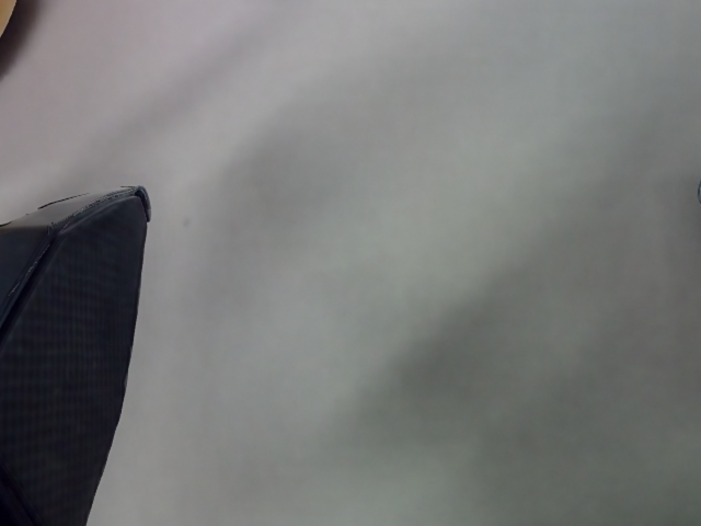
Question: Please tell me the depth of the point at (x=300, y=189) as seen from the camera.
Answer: Depth: 13 centimeters.

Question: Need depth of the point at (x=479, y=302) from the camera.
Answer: Depth: 13 centimeters.

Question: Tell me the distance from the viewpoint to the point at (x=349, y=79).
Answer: It's 13 centimeters away.

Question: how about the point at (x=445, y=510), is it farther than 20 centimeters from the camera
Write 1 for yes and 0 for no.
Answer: 0

